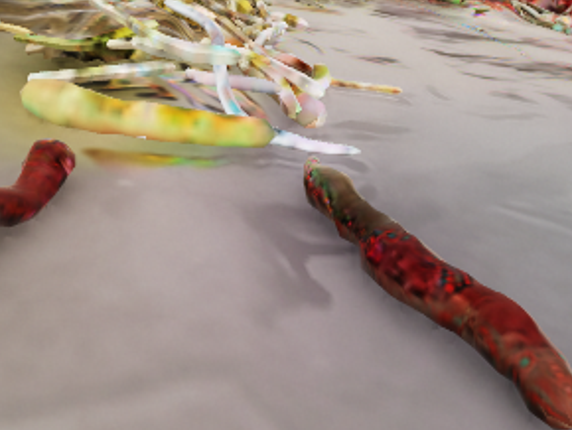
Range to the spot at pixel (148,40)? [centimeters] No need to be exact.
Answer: 21 cm.
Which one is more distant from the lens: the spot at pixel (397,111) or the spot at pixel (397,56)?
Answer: The spot at pixel (397,56).
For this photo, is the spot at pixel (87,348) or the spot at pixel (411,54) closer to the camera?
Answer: The spot at pixel (87,348).
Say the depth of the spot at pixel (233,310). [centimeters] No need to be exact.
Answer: 12 cm.
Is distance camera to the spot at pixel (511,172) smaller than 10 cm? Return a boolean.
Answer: False
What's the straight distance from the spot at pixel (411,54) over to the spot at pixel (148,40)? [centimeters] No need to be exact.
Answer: 15 cm.
